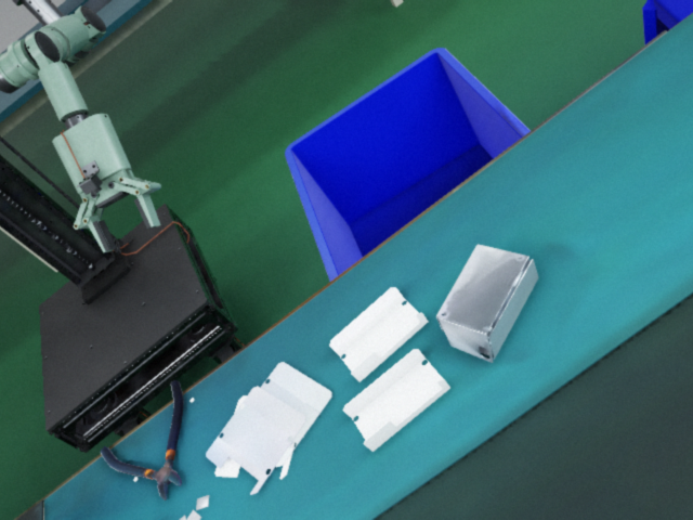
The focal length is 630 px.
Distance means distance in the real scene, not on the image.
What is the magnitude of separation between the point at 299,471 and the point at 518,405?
233mm

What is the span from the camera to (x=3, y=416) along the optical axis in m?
2.379

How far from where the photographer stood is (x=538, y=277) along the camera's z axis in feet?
2.140

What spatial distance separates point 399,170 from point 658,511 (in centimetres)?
110.3

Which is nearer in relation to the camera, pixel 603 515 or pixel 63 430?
pixel 603 515

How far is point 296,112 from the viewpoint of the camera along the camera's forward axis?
271.9cm

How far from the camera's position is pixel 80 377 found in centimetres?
163.5

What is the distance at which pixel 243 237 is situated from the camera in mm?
2323

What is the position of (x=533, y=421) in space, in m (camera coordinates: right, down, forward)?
(0.167, 0.145, 0.570)

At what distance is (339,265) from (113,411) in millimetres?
899

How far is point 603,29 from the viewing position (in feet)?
6.689

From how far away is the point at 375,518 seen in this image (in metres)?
0.578

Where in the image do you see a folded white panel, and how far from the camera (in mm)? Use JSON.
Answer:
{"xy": [388, 415], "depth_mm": 636}

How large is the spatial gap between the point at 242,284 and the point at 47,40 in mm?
1260

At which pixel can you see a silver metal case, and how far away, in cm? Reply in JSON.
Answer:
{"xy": [483, 295], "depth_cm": 62.1}

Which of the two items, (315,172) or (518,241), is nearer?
(518,241)

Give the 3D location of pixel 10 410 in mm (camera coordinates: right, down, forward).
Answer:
(-1301, 580, 2385)

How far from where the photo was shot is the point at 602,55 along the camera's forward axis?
196.4 cm

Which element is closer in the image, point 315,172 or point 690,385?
point 690,385
